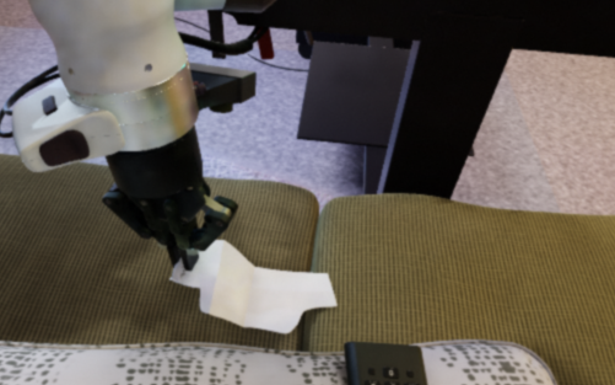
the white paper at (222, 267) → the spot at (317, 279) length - 11.0 cm
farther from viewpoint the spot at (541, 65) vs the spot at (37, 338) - the spot at (541, 65)
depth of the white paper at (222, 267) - 47.8 cm
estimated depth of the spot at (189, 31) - 179.8 cm
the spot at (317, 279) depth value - 51.5 cm
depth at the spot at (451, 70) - 52.7 cm
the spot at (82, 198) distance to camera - 58.3 cm
